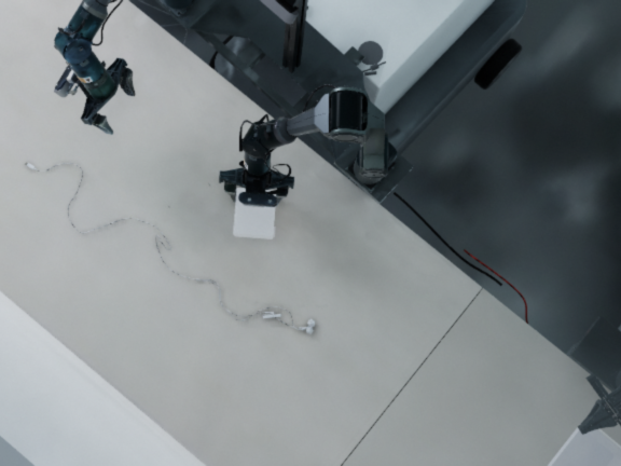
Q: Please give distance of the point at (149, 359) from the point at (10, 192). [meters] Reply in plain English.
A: About 0.49 m.
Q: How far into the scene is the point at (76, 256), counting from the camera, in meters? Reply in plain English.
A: Estimated at 2.54 m.
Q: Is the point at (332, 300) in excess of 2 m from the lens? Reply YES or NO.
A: YES
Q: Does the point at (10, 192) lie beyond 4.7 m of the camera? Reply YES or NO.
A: NO
